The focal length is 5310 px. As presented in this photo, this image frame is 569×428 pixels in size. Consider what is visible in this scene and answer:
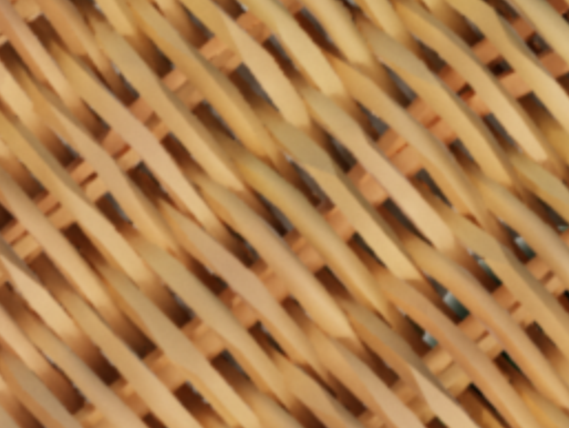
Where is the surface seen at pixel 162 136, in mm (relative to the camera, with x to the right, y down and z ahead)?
(-15, -10, 652)

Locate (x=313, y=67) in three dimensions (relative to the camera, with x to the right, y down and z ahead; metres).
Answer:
(0.004, -0.018, 0.652)

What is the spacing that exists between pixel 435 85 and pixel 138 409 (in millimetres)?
54

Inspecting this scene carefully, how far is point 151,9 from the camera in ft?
2.153

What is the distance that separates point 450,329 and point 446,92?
3.0cm

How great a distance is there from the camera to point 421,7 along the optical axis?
25.82 inches

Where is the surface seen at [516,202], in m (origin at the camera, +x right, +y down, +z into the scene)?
(0.028, -0.001, 0.644)

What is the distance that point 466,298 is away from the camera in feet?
2.099

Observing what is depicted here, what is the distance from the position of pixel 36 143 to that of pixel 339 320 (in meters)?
0.044

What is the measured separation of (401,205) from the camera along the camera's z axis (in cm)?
64.4

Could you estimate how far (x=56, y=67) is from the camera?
65.5 cm

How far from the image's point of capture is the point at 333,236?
642 millimetres

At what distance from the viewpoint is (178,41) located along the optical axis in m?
0.652

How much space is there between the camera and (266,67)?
0.651m

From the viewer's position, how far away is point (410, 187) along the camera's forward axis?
645 mm
